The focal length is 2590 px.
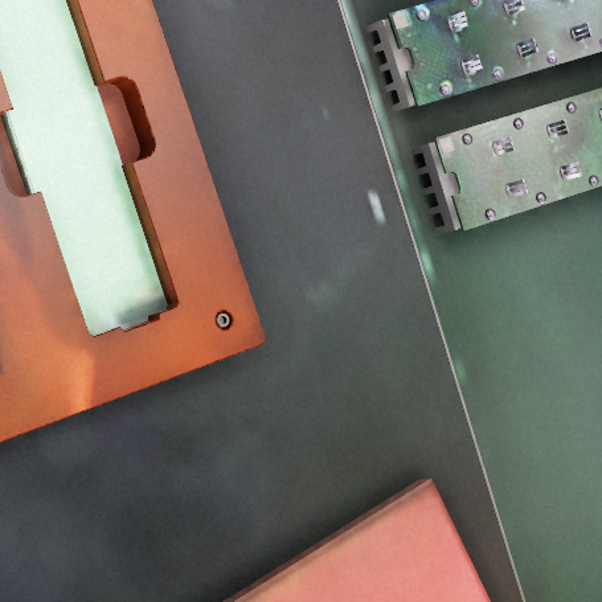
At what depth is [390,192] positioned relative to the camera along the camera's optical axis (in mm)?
1143

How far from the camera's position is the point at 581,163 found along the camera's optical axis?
116.7 cm

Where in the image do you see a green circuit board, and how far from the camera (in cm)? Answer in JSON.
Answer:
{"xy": [561, 146], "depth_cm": 116.3}

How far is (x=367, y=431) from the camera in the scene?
44.20 inches

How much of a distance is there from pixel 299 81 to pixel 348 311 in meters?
0.102

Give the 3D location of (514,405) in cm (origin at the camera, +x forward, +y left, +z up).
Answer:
(116.4, -9.6, -4.7)

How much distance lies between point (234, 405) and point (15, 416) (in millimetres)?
119

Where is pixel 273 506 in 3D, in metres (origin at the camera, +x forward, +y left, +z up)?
(1.096, 0.012, -0.086)

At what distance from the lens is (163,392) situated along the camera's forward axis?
1077mm

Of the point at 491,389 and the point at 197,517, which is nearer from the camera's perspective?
the point at 197,517

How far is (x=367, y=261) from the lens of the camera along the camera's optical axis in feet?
3.717

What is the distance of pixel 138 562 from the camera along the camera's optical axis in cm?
106.3

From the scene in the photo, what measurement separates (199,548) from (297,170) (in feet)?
0.557

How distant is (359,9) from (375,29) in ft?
0.042

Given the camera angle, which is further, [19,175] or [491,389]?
[491,389]

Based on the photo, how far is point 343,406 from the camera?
1.118 meters

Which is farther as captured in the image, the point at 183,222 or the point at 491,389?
the point at 491,389

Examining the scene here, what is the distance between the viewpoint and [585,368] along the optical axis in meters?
1.185
